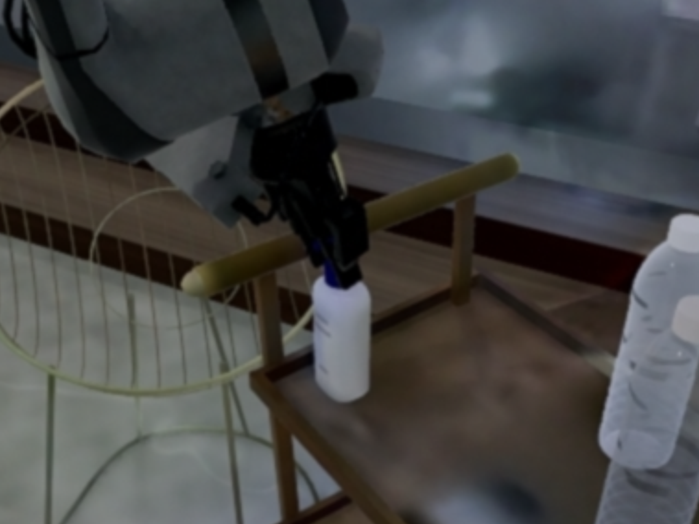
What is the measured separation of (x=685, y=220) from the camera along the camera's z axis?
0.702 m

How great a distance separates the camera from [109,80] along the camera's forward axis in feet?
1.643

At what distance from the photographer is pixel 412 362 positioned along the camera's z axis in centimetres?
91.6

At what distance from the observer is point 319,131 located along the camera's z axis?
0.686 m

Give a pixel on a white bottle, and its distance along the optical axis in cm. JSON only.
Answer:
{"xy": [351, 310], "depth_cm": 80.4}

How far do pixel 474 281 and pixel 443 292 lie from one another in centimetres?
4.9

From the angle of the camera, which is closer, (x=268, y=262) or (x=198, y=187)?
(x=198, y=187)

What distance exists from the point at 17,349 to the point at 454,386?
2.072 feet

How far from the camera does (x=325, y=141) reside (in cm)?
69.4

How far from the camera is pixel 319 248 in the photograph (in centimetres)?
78.0

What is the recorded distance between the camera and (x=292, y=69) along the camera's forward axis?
21.22 inches

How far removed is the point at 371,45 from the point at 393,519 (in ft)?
1.172

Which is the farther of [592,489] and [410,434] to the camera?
[410,434]

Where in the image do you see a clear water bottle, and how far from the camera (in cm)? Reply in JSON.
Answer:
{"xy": [663, 475], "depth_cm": 60.8}

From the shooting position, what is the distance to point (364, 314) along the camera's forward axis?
81.6cm

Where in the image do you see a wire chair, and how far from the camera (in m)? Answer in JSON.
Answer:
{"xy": [225, 386], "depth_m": 1.278}

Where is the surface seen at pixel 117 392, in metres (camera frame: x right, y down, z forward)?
(-0.304, 0.170, 1.187)

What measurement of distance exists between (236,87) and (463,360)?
470 mm

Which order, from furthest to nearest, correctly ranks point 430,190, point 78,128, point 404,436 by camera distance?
1. point 430,190
2. point 404,436
3. point 78,128

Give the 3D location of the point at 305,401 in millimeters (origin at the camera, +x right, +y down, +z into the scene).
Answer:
(-42, 131, 861)
